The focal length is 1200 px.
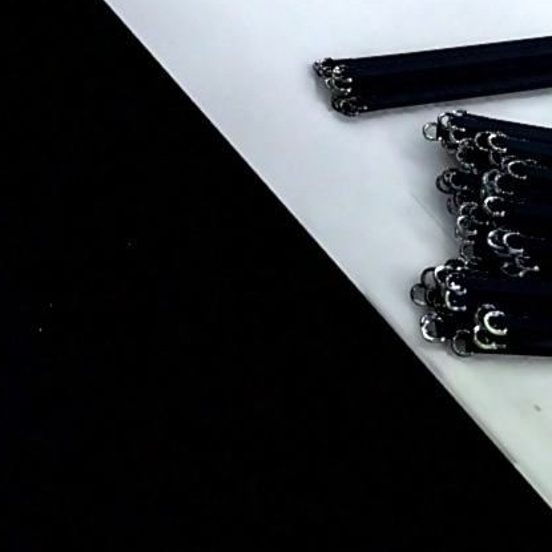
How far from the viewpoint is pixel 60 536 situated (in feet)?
5.692

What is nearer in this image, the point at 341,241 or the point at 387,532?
the point at 341,241

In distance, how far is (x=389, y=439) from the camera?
189.0 centimetres

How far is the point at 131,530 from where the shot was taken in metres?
1.752

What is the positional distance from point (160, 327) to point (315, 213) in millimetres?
865

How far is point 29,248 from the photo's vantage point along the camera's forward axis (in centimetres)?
207.4

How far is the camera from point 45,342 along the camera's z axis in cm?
194.9

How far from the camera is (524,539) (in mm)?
1801

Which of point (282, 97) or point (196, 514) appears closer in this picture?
point (282, 97)

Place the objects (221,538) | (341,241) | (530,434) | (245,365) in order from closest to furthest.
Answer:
(530,434), (341,241), (221,538), (245,365)

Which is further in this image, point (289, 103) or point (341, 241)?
point (289, 103)

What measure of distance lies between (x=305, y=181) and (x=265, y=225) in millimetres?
963

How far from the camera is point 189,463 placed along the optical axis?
72.06 inches

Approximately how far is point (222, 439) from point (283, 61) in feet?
2.430

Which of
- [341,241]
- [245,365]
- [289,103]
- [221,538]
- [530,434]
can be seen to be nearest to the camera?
[530,434]

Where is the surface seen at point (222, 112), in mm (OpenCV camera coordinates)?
(-56, -171, 1250)

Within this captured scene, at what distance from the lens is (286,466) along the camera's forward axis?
1843mm

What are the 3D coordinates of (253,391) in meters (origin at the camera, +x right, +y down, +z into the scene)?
(-0.036, 0.184, 1.924)

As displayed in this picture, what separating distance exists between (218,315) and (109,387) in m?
0.228

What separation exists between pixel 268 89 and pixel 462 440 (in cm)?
82.6

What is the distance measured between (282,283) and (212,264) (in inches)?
5.03

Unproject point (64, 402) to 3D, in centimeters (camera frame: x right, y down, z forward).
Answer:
(-33.0, 19.7, 188.0)

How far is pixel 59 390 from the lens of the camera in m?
1.893
